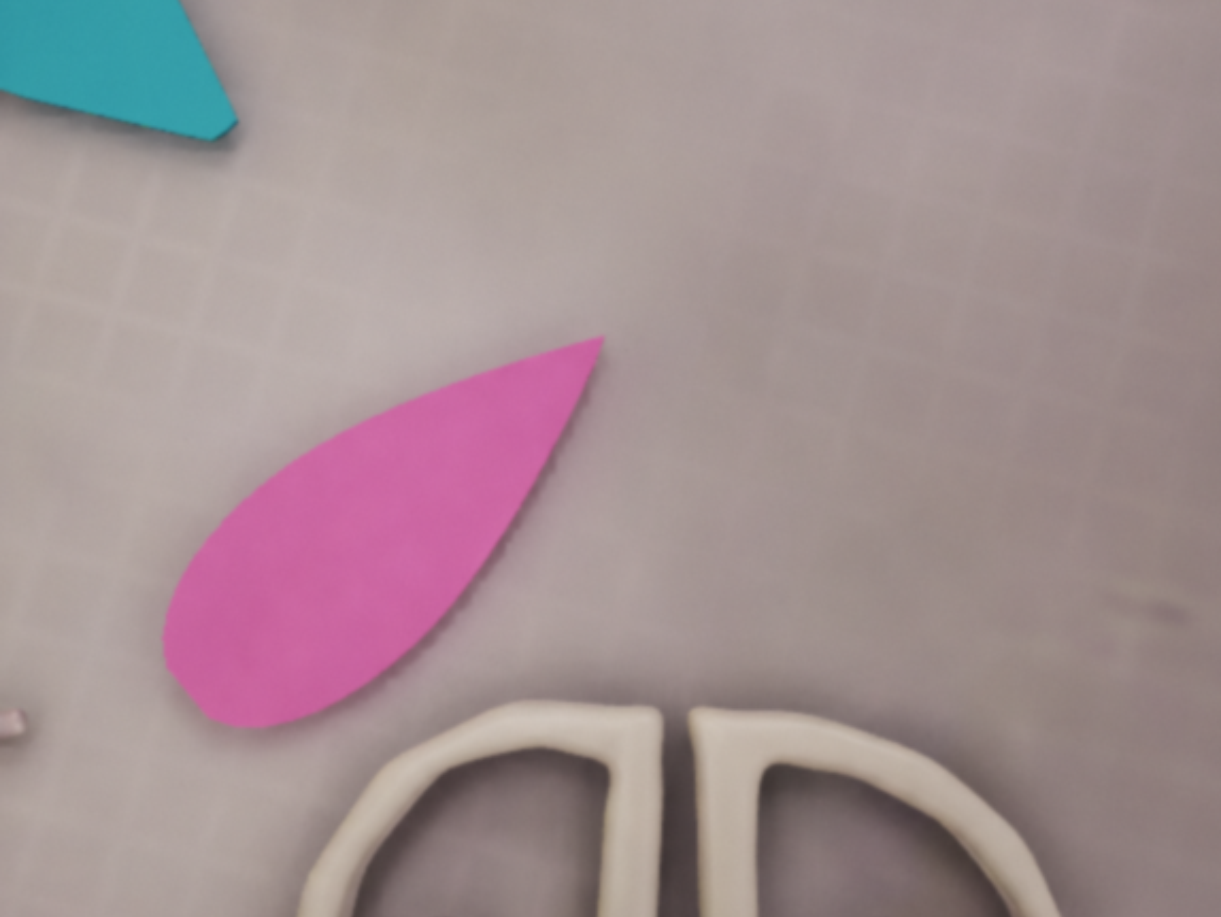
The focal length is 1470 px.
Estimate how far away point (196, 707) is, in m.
0.176
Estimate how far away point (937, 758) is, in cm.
17.5
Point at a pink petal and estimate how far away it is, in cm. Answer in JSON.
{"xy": [330, 567], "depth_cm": 17.4}
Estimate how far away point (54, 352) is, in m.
0.181
